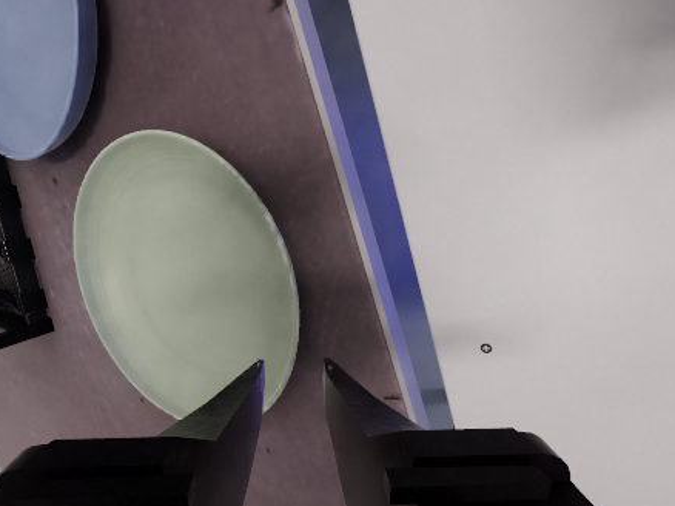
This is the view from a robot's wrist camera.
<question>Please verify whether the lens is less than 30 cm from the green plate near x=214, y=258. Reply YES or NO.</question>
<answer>YES</answer>
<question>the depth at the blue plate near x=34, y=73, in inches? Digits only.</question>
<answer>9.7</answer>
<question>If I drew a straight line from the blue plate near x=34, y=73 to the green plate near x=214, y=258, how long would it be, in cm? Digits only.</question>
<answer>21.5</answer>
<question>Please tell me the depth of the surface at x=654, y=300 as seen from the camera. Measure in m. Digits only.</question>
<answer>0.136</answer>
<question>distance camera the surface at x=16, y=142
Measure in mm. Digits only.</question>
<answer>254</answer>
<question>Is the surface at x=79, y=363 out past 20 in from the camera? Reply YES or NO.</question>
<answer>NO</answer>
